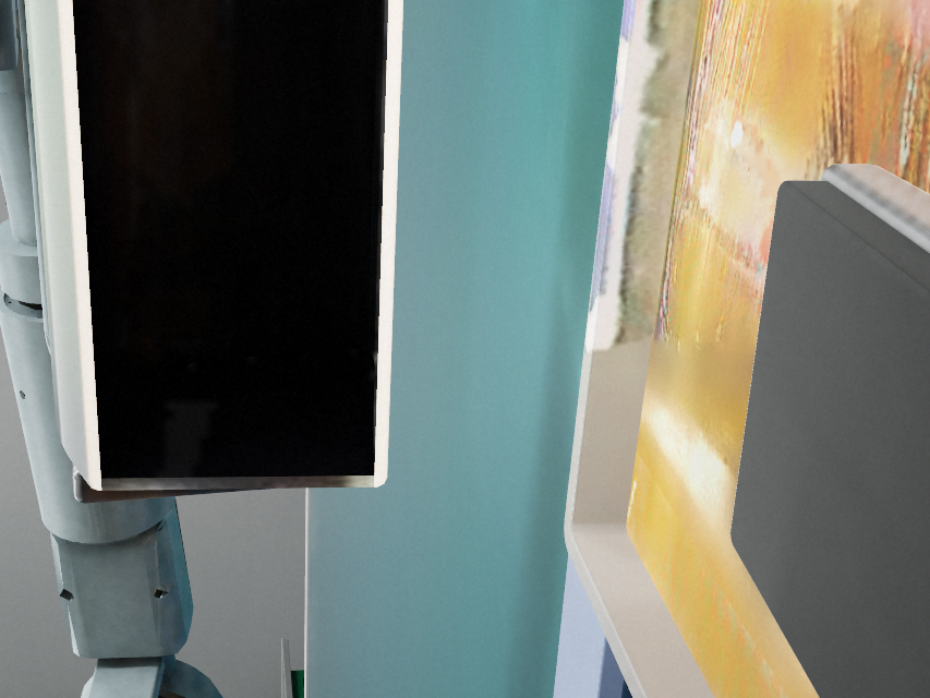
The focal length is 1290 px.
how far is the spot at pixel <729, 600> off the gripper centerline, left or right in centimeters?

Right: 10.2 cm.

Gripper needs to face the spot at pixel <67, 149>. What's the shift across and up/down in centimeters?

Left: 2.1 cm; up: 1.0 cm.

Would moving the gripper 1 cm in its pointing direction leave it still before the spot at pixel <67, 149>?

Yep.

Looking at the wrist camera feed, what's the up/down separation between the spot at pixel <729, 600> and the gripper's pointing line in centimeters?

Down: 14.7 cm.

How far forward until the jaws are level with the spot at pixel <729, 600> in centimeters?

19.1 cm.

